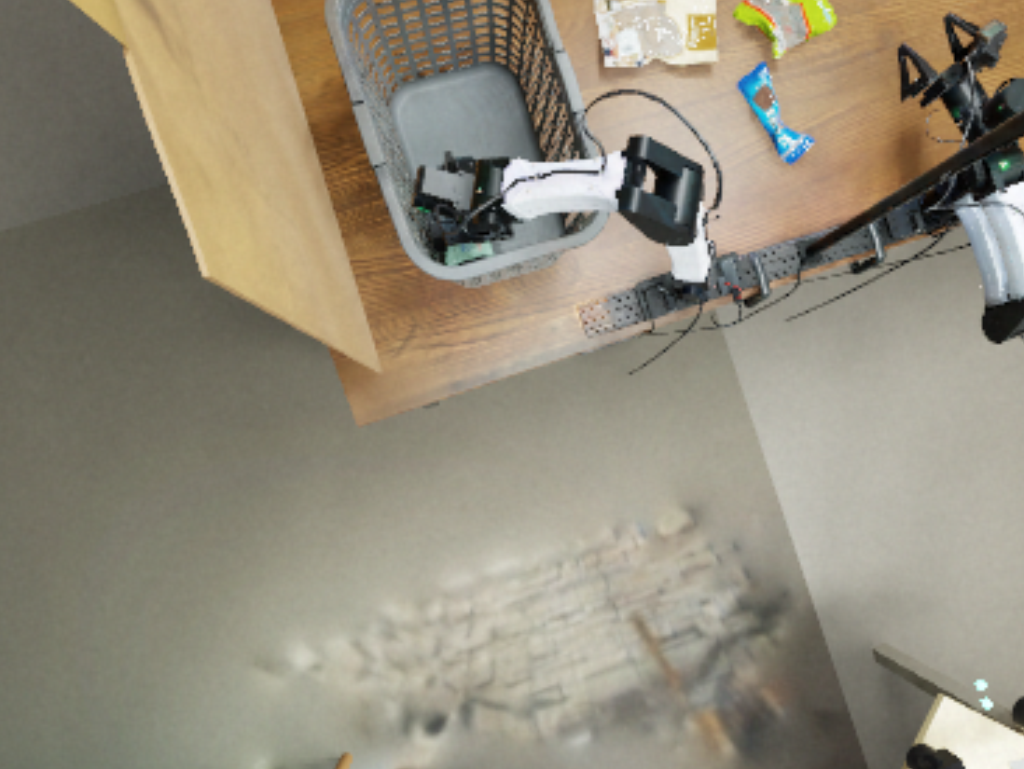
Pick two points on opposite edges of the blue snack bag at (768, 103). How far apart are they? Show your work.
Real span ≈ 18.0 cm
Opposite edges: (749, 72), (801, 156)
Apparent span = √((801 − 749)² + (156 − 72)²) = 99 px
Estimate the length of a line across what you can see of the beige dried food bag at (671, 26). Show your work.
Real span ≈ 21.3 cm
Opposite edges: (598, 26), (715, 26)
Apparent span = 715 − 598 = 117 px
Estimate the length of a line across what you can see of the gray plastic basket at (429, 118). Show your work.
Real span ≈ 30.8 cm
Opposite edges: (364, 141), (575, 75)
Apparent span = √((575 − 364)² + (141 − 75)²) = 221 px
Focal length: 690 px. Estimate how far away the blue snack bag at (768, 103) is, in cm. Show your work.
Depth = focal length × real span / apparent span = 690 × 18.0 / 99 = 125.5 cm
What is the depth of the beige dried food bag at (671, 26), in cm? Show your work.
Depth = focal length × real span / apparent span = 690 × 21.3 / 117 = 125.6 cm
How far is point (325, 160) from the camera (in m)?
1.20
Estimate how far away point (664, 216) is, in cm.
83.8
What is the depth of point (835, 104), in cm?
131.8
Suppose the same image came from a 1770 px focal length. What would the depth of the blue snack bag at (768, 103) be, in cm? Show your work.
Depth = focal length × real span / apparent span = 1770 × 18.0 / 99 = 321.8 cm
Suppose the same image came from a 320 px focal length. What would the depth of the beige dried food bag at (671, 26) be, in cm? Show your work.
Depth = focal length × real span / apparent span = 320 × 21.3 / 117 = 58.3 cm
